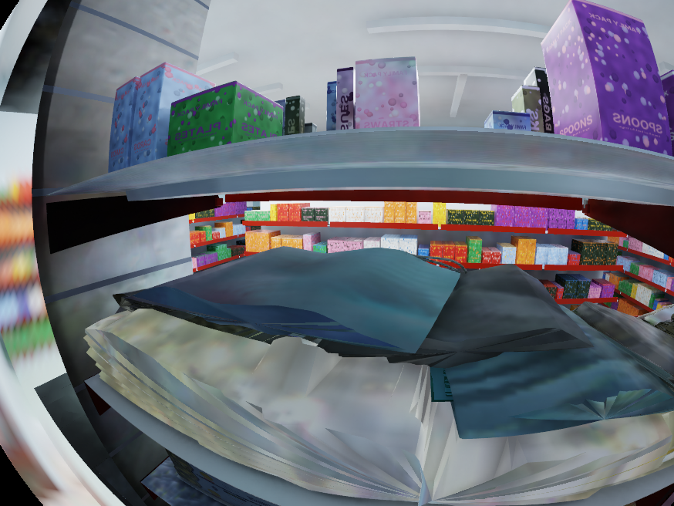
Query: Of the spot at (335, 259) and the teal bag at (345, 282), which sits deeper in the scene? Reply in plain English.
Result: The spot at (335, 259) is more distant.
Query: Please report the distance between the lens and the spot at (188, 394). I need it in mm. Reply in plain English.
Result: Maybe 284 mm.
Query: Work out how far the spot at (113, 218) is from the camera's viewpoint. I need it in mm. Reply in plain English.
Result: Maybe 457 mm.
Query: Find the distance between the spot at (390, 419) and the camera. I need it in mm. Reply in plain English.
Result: The depth is 225 mm.
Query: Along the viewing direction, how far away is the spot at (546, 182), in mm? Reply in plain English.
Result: I'd estimate 238 mm.
